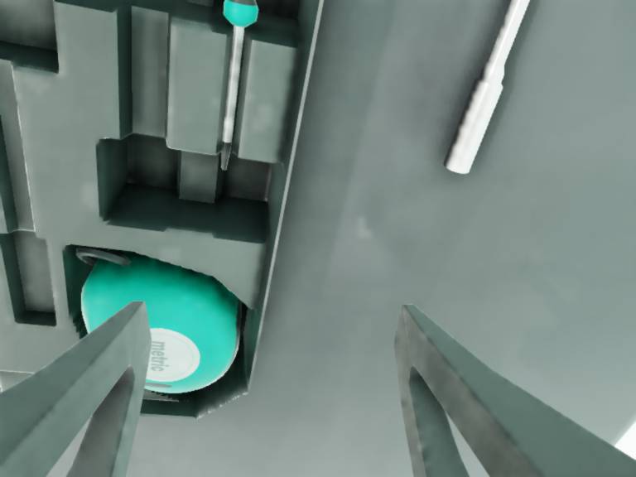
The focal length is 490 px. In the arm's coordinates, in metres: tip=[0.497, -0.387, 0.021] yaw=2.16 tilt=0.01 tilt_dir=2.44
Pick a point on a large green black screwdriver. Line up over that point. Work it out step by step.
Large green black screwdriver: pixel (473, 121)
Where the gripper would land: (276, 196)
Error right in the picture ≈ 0.067 m
Error up in the picture ≈ 0.026 m
Picture right, in the arm's axes = (cos(yaw), sin(yaw)) = (cos(2.16), sin(2.16)) = (-0.556, 0.831)
Picture up, in the arm's axes = (-sin(yaw), cos(yaw)) = (-0.831, -0.556)
Move = error right × picture right + error up × picture up = 0.067 × (-0.556, 0.831) + 0.026 × (-0.831, -0.556) = (-0.059, 0.041) m
Target = tip + move = (0.497, -0.387) + (-0.059, 0.041) = (0.438, -0.346) m
Length of the move = √((-0.059)² + 0.041²) = 0.072 m
Lined up before moving (within 0.02 m)? 0.072 ≥ 0.02, so no
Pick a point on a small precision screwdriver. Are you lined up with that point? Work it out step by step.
Small precision screwdriver: pixel (238, 16)
Where the gripper would land: (276, 196)
Error right in the picture ≈ -0.012 m
Error up in the picture ≈ 0.058 m
Picture right, in the arm's axes = (cos(yaw), sin(yaw)) = (cos(2.16), sin(2.16)) = (-0.556, 0.831)
Picture up, in the arm's axes = (-sin(yaw), cos(yaw)) = (-0.831, -0.556)
Move = error right × picture right + error up × picture up = -0.012 × (-0.556, 0.831) + 0.058 × (-0.831, -0.556) = (-0.042, -0.042) m
Target = tip + move = (0.497, -0.387) + (-0.042, -0.042) = (0.455, -0.429) m
Length of the move = √((-0.042)² + (-0.042)²) = 0.059 m
Lined up (within 0.02 m)? 0.059 ≥ 0.02, so no
